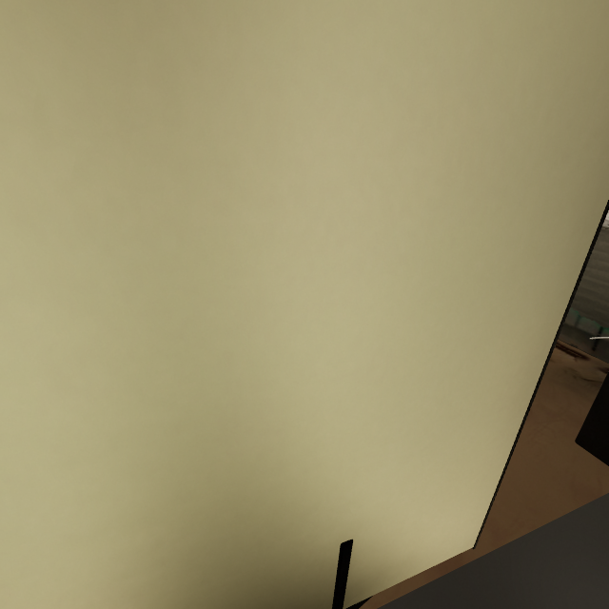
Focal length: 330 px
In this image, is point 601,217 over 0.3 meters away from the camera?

Yes

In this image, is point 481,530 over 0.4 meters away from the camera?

Yes

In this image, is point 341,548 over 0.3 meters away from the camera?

Yes

